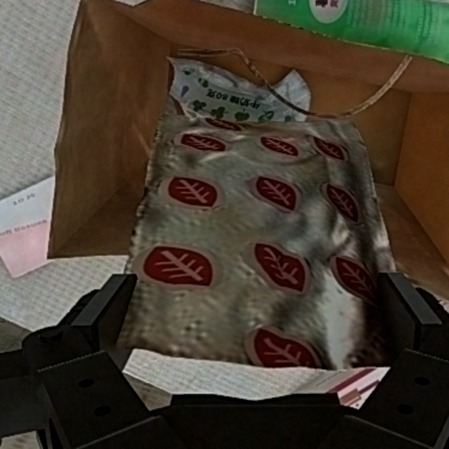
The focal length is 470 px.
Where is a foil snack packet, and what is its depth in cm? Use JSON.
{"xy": [211, 210], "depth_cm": 17.2}
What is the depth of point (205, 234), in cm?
16.3
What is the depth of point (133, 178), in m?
0.42
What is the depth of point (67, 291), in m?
0.57
